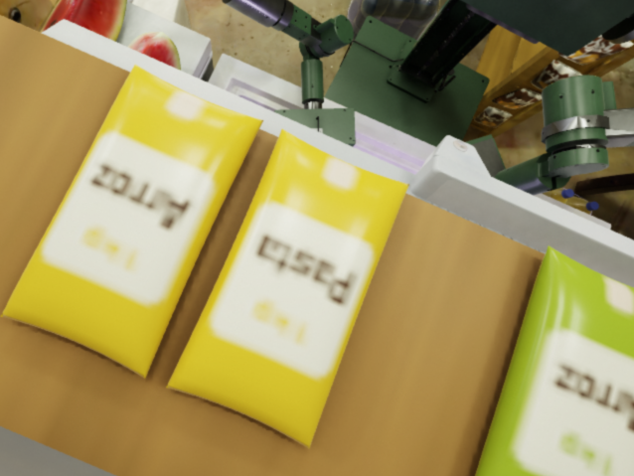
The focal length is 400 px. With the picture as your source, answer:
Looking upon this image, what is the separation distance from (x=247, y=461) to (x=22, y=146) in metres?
0.286

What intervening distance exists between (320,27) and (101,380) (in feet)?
2.211

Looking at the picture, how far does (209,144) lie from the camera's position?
0.868 ft

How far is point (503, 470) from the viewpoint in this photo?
0.288 meters

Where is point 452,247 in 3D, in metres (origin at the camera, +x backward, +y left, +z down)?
(-0.331, -0.104, 0.007)

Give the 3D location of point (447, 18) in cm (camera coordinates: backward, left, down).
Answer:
(-116.9, -36.6, -63.7)

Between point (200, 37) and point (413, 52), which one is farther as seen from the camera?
point (413, 52)

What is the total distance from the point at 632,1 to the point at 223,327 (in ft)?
2.590

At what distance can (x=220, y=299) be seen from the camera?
0.853 ft

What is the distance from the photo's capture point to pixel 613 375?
0.986 feet

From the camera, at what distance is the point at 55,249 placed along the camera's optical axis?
23.9 cm

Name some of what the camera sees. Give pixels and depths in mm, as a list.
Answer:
- packet (581,439): 291 mm

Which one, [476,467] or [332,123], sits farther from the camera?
[332,123]

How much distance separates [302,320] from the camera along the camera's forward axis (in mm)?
263

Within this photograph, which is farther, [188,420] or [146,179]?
[188,420]

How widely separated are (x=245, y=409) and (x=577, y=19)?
0.819 m

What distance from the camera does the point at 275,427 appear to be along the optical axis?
0.874 ft

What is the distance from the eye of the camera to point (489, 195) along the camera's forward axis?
1.114 feet
